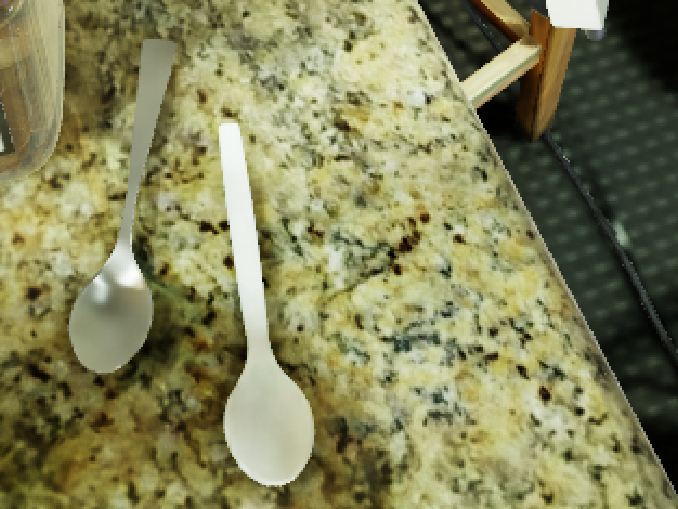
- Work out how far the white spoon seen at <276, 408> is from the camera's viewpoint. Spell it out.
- Six hundred eleven millimetres
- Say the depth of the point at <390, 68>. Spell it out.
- Six hundred eighty-seven millimetres
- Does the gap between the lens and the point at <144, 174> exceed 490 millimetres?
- Yes
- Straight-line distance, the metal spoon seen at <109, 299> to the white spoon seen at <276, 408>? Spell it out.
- Eighty-five millimetres
